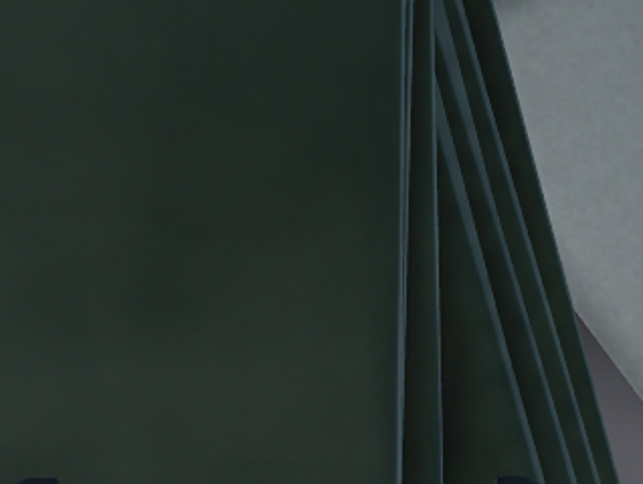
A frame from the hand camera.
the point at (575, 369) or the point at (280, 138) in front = point at (280, 138)
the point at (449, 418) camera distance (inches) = 7.4
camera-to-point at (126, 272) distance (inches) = 6.1
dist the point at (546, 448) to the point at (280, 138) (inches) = 2.9
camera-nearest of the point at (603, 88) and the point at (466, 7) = point at (466, 7)
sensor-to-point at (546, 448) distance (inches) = 8.2
